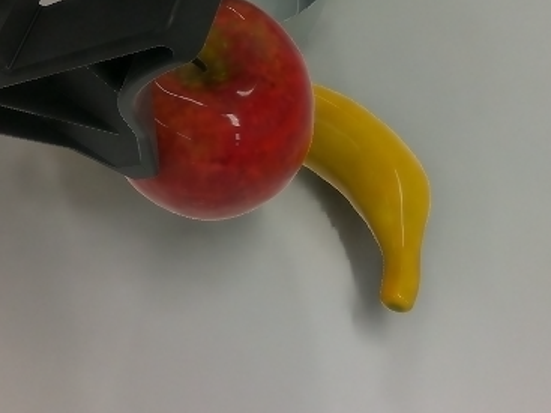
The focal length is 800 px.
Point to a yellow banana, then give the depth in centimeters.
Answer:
(344, 141), 32.8 centimeters

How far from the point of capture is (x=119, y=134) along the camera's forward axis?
0.777 ft

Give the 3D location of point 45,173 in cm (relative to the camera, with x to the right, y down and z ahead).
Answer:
(-10.2, -1.5, 35.2)

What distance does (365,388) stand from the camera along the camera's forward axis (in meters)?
0.321

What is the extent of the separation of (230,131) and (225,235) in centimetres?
9.8

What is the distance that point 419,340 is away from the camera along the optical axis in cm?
33.1

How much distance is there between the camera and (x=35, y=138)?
238mm

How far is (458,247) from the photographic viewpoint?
34.9cm

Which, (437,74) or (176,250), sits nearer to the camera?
(176,250)

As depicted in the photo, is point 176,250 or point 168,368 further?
point 176,250

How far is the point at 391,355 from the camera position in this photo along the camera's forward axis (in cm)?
32.7

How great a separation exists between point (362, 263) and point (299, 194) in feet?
0.138

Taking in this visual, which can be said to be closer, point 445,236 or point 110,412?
point 110,412

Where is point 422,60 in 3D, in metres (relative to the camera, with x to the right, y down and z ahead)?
(0.072, -0.071, 0.390)

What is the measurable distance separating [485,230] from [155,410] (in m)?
0.162

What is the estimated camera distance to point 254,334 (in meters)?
0.327

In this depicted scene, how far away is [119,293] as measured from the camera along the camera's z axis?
0.331 m

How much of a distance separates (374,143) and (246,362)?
0.337 feet
